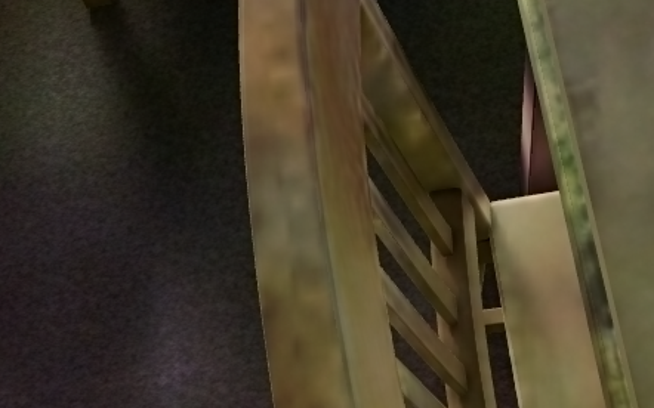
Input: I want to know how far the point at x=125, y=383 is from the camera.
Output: The depth is 1.49 m.
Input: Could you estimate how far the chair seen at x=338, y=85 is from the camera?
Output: The camera is 0.65 m from the chair seen at x=338, y=85.
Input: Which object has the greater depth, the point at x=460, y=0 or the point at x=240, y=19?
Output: It's the point at x=460, y=0.
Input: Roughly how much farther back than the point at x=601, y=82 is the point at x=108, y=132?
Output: That's about 0.95 m.
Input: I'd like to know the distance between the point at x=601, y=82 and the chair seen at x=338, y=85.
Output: That's roughly 0.19 m.
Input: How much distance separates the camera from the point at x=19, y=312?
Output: It's roughly 1.56 m from the lens.
